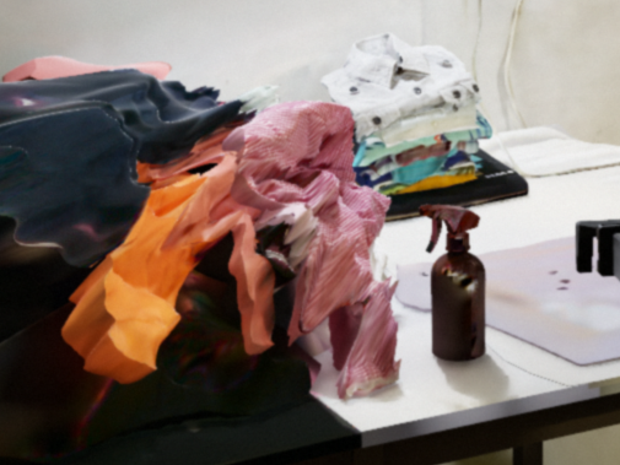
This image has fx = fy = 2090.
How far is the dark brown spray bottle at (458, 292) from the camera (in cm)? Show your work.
Real span: about 14.4 cm
Endpoints: (458, 253), (458, 361)
Apparent span = 361 - 253 = 108 px
Depth = focal length * real span / apparent span = 2090 * 14.4 / 108 = 278.7 cm
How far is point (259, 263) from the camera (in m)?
2.670
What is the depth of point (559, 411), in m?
2.695
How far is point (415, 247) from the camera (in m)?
3.122
